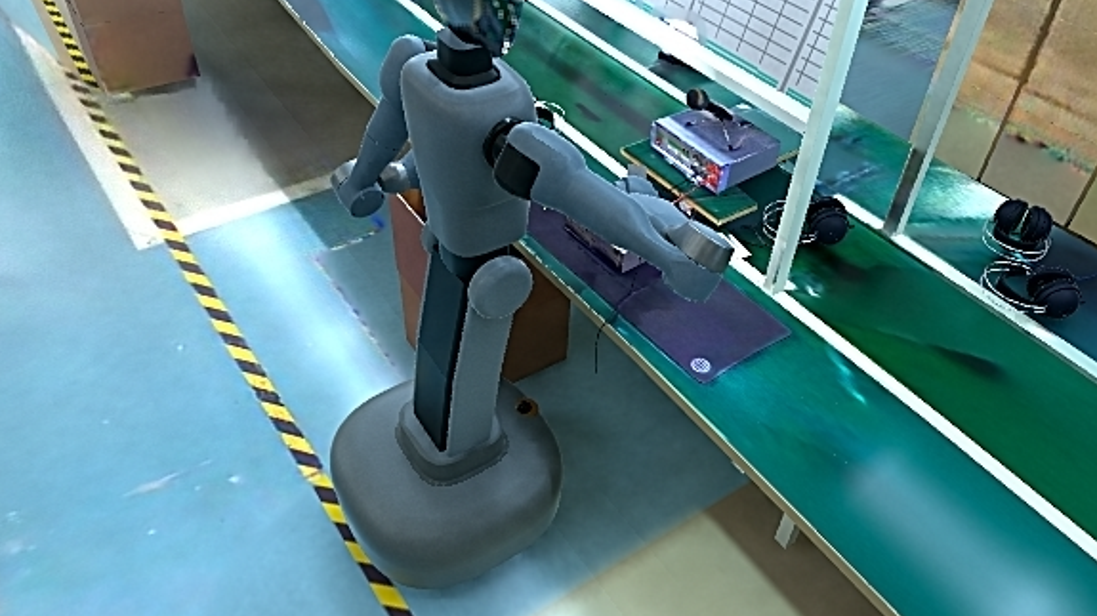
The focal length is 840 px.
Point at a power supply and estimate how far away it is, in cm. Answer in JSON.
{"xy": [716, 168], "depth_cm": 218.1}
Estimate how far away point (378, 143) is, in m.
1.787
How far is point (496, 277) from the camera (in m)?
1.726
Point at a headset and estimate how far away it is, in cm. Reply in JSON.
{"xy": [1061, 298], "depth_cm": 196.3}
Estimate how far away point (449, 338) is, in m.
1.869
